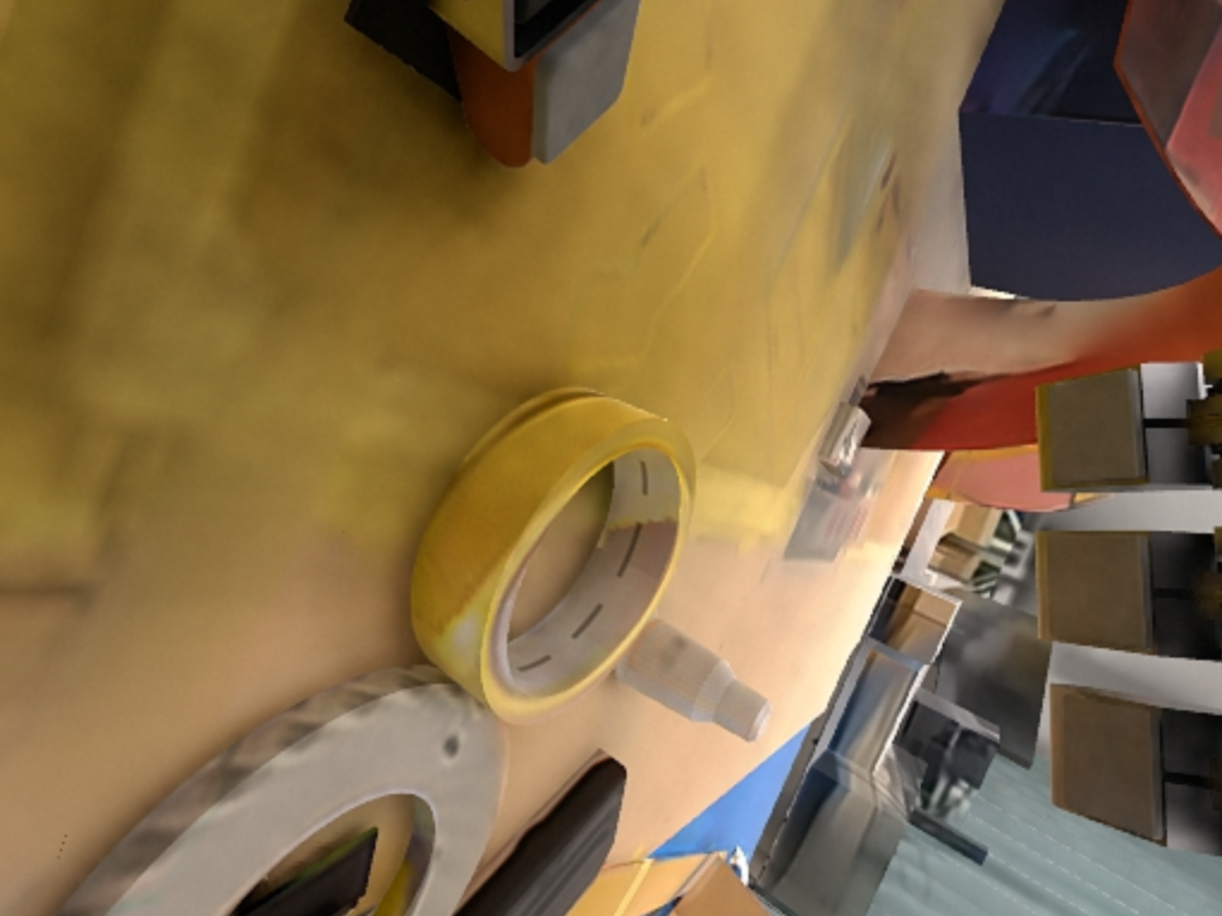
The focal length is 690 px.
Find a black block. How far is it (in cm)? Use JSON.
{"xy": [575, 828], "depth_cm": 27.4}
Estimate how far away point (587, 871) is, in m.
0.301
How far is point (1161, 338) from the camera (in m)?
0.357
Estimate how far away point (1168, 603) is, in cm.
15.8
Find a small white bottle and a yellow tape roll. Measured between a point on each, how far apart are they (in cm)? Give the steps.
Small white bottle: at (673, 663), depth ≈ 27.5 cm
Yellow tape roll: at (560, 441), depth ≈ 16.1 cm
Offset in the image plane ≈ 9.7 cm
Depth offset = 27.5 − 16.1 = 11.4 cm
Distance = √(offset in the image plane² + depth offset²) = √(9.7² + 11.4²) = 15.0 cm
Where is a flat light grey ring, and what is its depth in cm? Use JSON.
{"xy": [266, 802], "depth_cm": 14.2}
